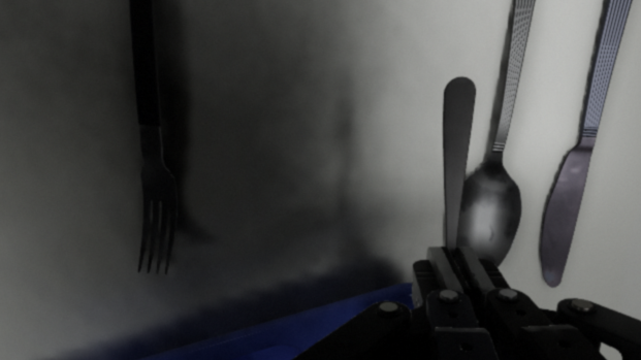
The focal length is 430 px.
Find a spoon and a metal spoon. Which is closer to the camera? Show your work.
Spoon: at (494, 188), depth: about 25.1 cm
Metal spoon: at (454, 111), depth: about 14.5 cm
Comparison: 14.5 < 25.1
Closer: metal spoon
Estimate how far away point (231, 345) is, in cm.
23.3
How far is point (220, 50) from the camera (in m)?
0.226
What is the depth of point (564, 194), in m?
0.250
